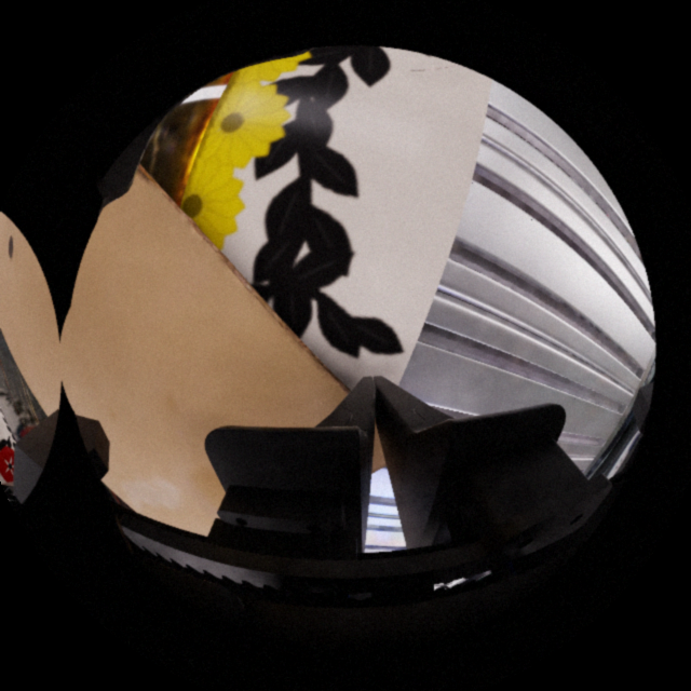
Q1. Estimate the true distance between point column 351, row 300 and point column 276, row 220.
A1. 46 mm

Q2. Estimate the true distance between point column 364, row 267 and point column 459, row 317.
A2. 49 mm

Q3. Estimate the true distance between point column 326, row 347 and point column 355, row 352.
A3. 13 mm

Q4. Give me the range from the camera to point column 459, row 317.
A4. 109 mm

